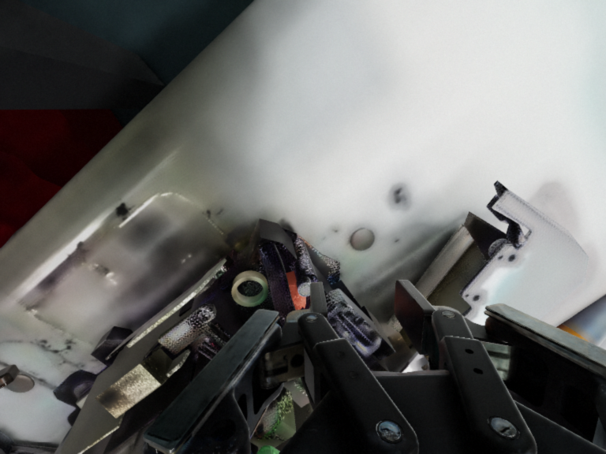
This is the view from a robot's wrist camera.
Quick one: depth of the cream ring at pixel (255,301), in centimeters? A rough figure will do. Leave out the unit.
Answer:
27
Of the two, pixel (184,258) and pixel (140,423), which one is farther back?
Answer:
pixel (184,258)
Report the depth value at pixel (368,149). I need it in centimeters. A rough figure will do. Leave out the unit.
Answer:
29
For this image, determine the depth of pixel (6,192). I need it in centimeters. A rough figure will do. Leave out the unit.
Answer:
54
